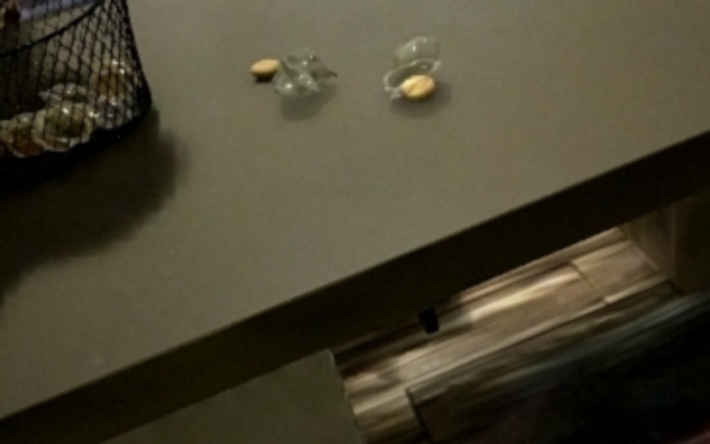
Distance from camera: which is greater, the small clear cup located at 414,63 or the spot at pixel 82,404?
small clear cup located at 414,63
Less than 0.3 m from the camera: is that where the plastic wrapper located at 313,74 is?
Nope
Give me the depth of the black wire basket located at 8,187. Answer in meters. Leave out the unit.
0.538
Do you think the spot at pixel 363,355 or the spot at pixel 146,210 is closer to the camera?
spot at pixel 146,210
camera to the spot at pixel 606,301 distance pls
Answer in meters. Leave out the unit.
1.508
